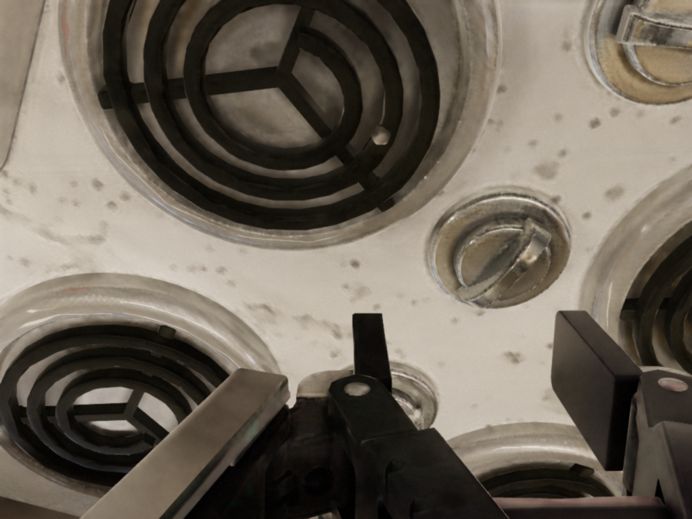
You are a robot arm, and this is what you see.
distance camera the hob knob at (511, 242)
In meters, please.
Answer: 0.238
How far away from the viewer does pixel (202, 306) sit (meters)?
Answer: 0.262
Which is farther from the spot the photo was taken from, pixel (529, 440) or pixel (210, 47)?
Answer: pixel (529, 440)
